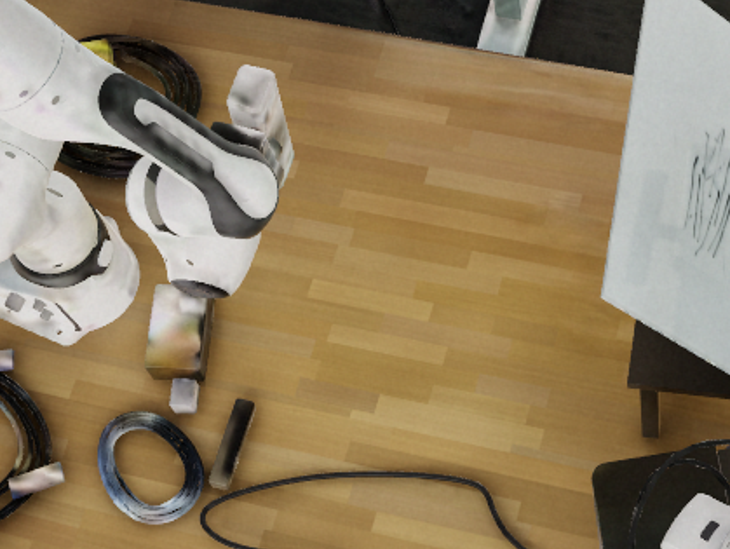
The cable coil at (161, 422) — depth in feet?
7.5 ft
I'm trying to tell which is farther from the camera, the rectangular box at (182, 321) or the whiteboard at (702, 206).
the rectangular box
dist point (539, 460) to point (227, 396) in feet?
1.3 ft
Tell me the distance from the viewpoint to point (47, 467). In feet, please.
7.5 ft
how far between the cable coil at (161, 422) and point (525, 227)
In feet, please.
1.7 ft
